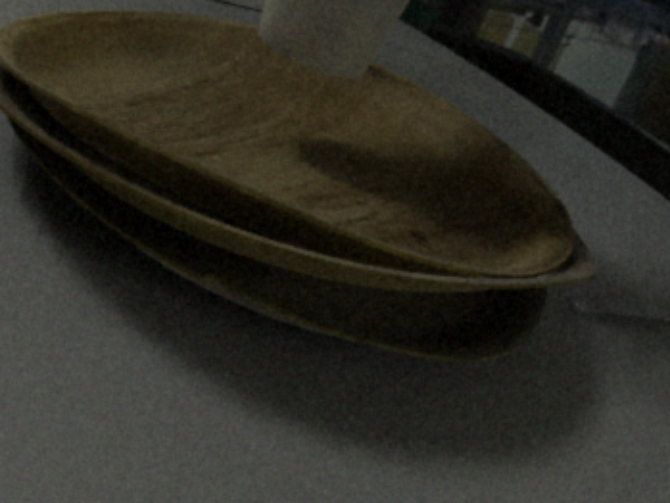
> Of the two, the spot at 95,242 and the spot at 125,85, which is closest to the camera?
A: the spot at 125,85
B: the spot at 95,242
B: the spot at 95,242
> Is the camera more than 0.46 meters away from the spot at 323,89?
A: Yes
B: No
B: No
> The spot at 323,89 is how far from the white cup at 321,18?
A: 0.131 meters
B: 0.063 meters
A: 0.131 meters
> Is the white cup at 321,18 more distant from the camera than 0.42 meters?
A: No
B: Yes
A: No
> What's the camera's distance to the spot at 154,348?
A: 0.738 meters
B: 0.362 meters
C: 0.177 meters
C: 0.177 meters
